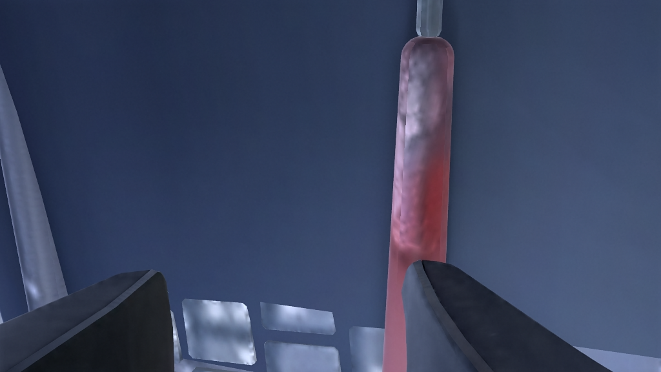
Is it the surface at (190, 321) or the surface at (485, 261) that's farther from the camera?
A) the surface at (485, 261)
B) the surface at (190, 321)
B)
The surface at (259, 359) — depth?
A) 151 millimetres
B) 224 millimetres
A)
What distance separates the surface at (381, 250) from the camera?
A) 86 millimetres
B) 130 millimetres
B)
